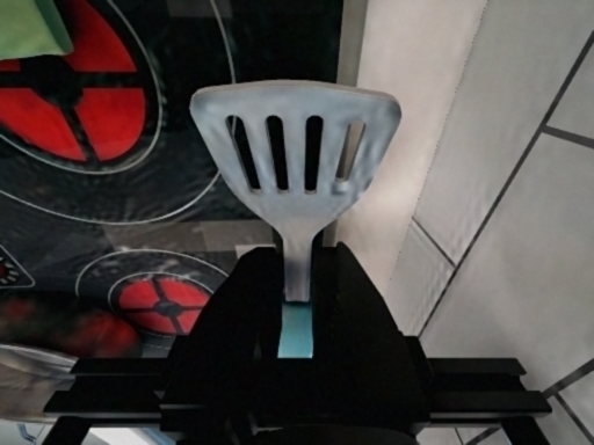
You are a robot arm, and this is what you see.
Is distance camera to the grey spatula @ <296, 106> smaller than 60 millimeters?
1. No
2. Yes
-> 2
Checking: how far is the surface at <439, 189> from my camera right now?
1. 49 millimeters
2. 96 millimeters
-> 2
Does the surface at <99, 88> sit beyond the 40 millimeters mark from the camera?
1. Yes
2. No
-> 1
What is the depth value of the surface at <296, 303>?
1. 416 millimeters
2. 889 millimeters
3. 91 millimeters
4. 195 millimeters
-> 3
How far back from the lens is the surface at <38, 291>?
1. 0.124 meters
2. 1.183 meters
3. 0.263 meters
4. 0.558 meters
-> 1
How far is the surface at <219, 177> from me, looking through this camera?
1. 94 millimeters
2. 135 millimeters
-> 1
